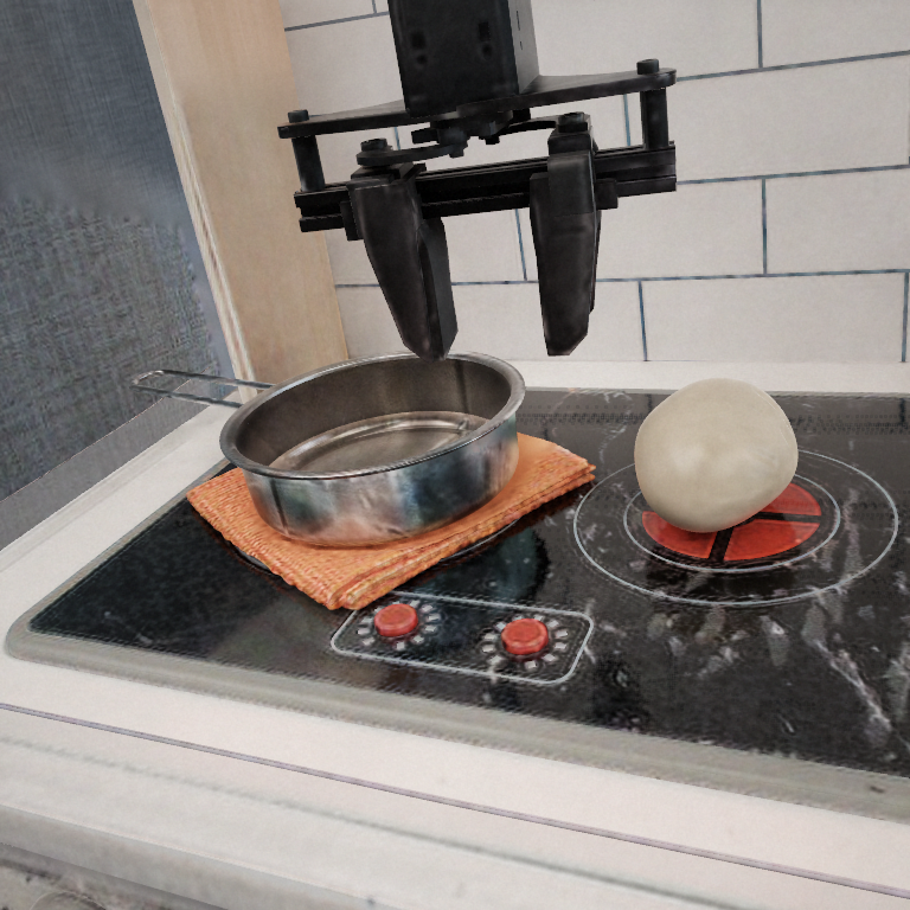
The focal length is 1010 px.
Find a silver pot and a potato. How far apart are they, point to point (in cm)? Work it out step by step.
Silver pot: pixel (315, 462), depth: about 36.1 cm
Potato: pixel (715, 467), depth: about 26.3 cm
Difference in the image plane: about 11.8 cm
Depth difference = 36.1 - 26.3 = 9.8 cm
Distance = sqrt(difference in the image plane^2 + depth difference^2) = sqrt(11.8^2 + 9.8^2) = 15.3 cm
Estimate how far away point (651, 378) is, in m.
0.41
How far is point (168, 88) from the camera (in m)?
0.37
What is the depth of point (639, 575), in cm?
27.4
